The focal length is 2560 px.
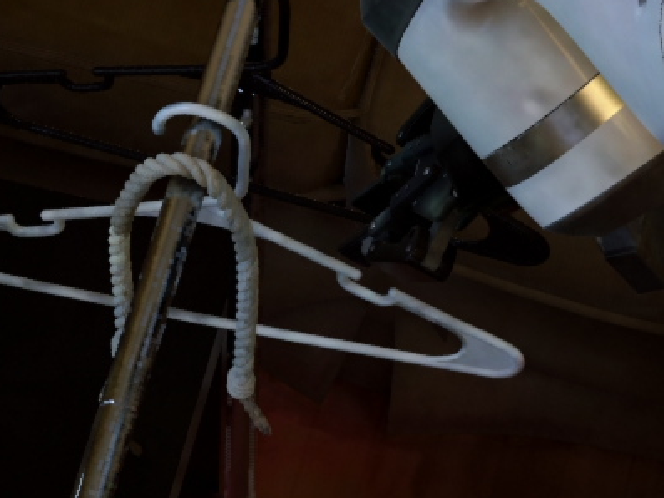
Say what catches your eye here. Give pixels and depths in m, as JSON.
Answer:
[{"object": "white plastic hanger", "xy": [484, 358], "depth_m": 1.611}, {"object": "white rope", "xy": [122, 289], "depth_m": 1.545}]

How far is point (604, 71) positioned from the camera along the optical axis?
1.036m

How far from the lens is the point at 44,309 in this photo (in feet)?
6.082

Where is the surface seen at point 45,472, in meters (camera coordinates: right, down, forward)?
(-0.200, 0.156, 1.785)

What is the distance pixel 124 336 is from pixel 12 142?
765 millimetres

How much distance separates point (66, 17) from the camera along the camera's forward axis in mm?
1979

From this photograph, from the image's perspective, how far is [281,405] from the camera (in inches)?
91.96

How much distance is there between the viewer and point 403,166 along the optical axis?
146.0 centimetres

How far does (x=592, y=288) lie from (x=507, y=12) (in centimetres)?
83.0

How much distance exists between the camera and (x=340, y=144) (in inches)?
79.23

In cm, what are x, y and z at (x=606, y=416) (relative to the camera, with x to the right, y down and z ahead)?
(24.0, 14.7, 226.3)

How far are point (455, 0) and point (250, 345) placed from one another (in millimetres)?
444

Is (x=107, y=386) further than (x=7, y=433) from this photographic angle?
No

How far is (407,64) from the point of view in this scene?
4.000ft

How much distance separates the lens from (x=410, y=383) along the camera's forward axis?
2.259m

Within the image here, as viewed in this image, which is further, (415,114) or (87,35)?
(87,35)

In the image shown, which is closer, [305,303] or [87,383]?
[87,383]

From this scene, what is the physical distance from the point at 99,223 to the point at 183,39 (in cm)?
17.4
